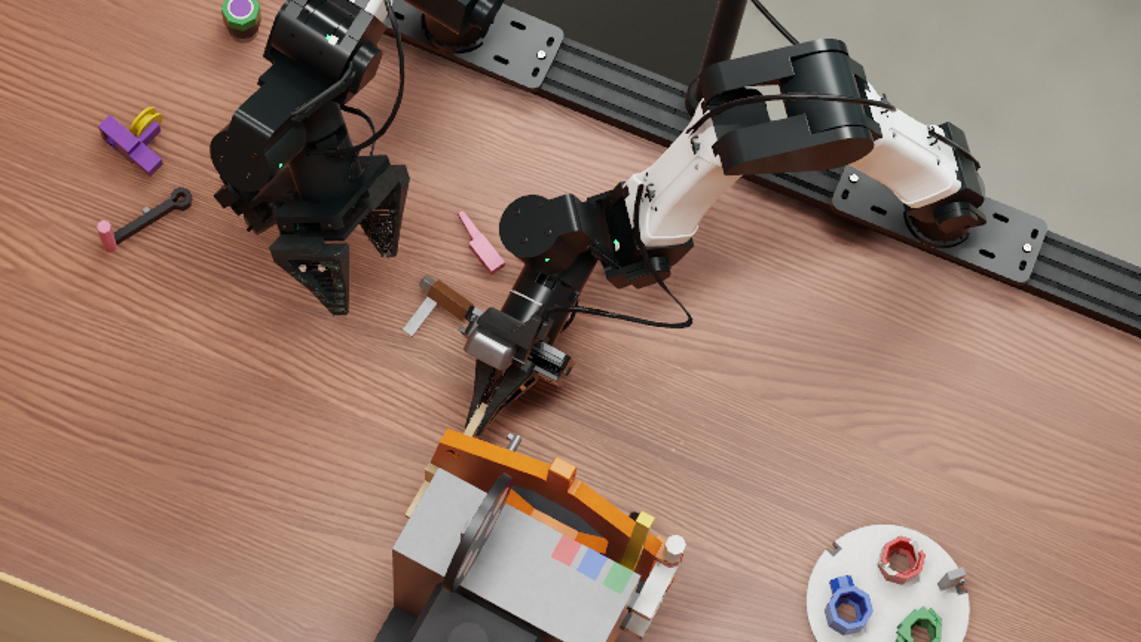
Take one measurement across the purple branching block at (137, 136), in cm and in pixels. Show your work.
Real size ~ 5.2 cm
Edges: (122, 154), (158, 113)
Apparent size = sqrt((158 - 122)**2 + (154 - 113)**2) = 55 px
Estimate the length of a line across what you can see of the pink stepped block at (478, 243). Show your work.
Real size ~ 6.3 cm
Edges: (460, 221), (499, 270)
Apparent size = sqrt((499 - 460)**2 + (270 - 221)**2) = 63 px
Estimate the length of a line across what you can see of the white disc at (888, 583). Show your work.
Real size ~ 14.4 cm
Edges: (808, 583), (964, 583)
Apparent size = 964 - 808 = 156 px
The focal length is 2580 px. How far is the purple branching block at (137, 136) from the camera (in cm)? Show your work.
Depth = focal length * real size / apparent size = 2580 * 5.2 / 55 = 243.9 cm
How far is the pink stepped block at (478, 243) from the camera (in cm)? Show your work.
Depth = focal length * real size / apparent size = 2580 * 6.3 / 63 = 258.0 cm
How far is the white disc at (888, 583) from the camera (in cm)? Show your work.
Depth = focal length * real size / apparent size = 2580 * 14.4 / 156 = 238.2 cm
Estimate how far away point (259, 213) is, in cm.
221.3
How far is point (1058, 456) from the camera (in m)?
2.412
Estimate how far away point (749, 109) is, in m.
2.134
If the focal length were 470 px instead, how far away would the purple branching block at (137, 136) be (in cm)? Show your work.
Depth = focal length * real size / apparent size = 470 * 5.2 / 55 = 44.4 cm
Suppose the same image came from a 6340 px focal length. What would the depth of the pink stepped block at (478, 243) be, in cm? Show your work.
Depth = focal length * real size / apparent size = 6340 * 6.3 / 63 = 634.0 cm
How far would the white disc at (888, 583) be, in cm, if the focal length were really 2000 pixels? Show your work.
Depth = focal length * real size / apparent size = 2000 * 14.4 / 156 = 184.6 cm
